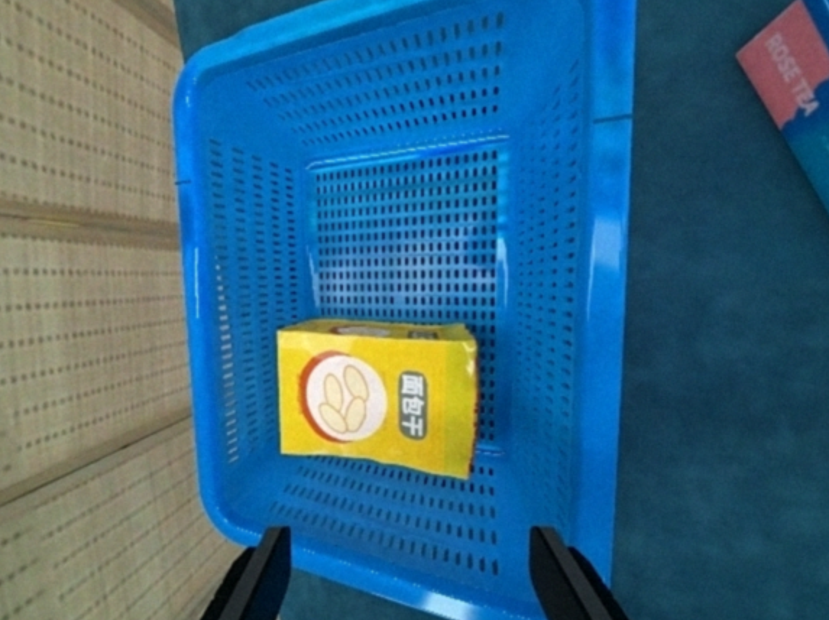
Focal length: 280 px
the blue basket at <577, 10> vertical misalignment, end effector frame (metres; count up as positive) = 0.219
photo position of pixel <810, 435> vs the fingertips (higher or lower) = higher
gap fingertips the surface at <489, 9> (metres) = 0.242
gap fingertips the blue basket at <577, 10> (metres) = 0.236
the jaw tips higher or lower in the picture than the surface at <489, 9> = lower
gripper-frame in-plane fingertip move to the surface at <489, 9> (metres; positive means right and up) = 0.042, 0.232
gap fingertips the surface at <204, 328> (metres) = 0.185
